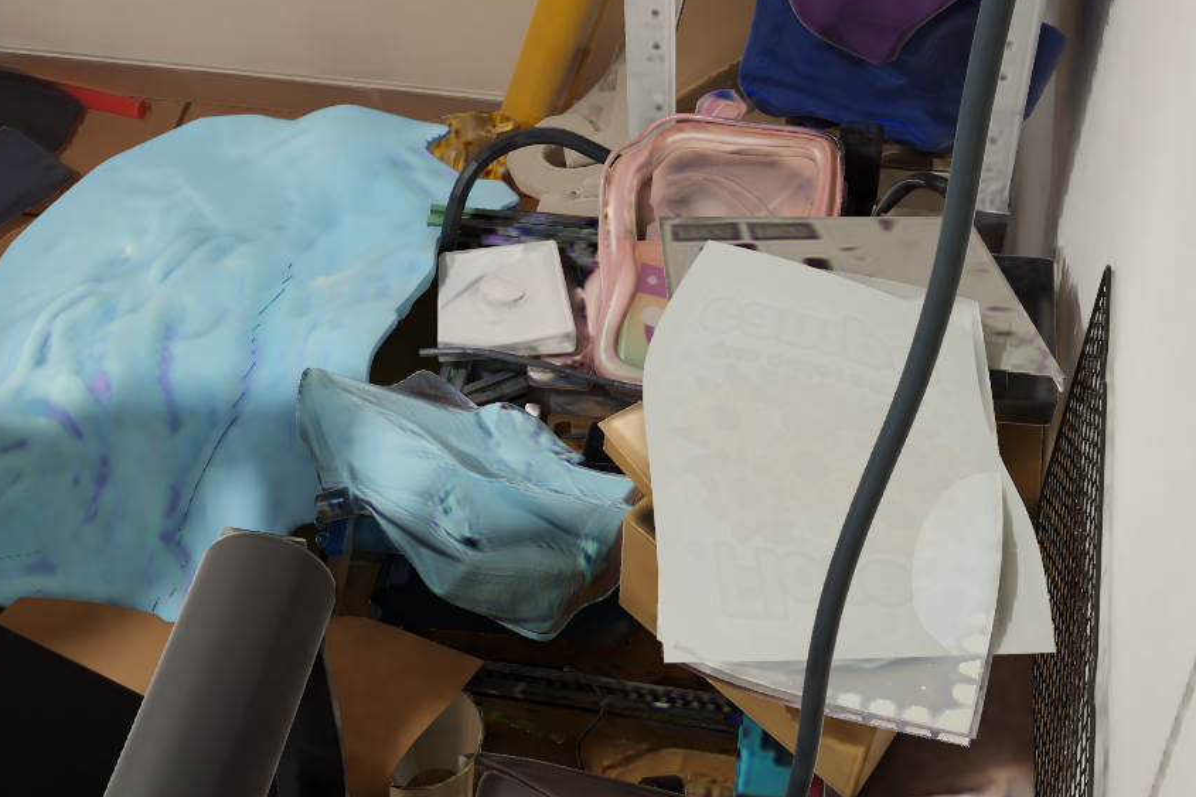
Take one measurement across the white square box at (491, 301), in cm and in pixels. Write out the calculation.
Actual size ≈ 9.5 cm
Endpoints: (438, 305), (568, 296)
Size in the image = √((568 - 438)² + (305 - 296)²) = 130 px
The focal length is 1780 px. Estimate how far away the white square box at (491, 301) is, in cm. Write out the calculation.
Depth = focal length × actual size / size in the image = 1780 × 9.5 / 130 = 130.1 cm
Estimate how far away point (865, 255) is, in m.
1.14
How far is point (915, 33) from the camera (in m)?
1.28
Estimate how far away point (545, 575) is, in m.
1.12
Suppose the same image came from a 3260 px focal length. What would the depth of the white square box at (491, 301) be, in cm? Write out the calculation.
Depth = focal length × actual size / size in the image = 3260 × 9.5 / 130 = 238.2 cm
